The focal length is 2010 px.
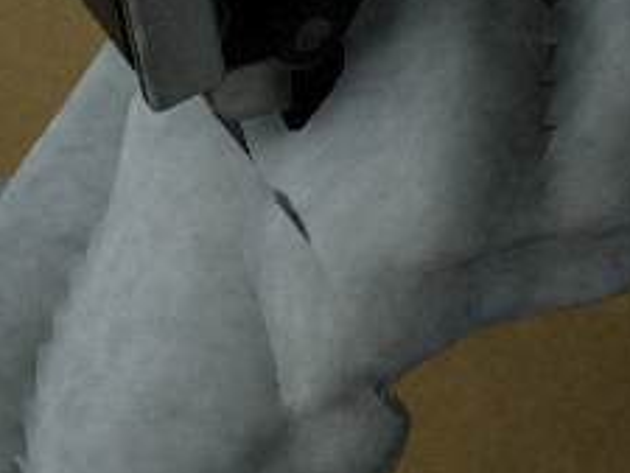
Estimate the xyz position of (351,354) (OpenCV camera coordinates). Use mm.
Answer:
(5, 16, 274)

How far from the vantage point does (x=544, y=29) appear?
0.280 metres

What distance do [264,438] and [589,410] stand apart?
0.698 feet

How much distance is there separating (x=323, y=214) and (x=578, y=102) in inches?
1.46

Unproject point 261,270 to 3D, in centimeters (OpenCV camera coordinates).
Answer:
(-0.7, 0.5, 27.8)

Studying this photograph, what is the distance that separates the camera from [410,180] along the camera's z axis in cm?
26.3

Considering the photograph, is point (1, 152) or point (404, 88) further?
point (1, 152)

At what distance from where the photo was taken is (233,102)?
27.2 cm

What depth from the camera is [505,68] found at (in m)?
0.264

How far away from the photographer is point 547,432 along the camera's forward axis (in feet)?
1.592

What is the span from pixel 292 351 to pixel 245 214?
0.068ft

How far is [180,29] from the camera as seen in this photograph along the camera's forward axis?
0.246 metres

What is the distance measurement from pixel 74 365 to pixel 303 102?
56 mm

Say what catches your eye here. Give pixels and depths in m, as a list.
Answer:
- small white cloth (253,337): 0.287 m

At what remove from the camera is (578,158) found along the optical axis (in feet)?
0.885

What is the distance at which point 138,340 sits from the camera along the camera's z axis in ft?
0.954
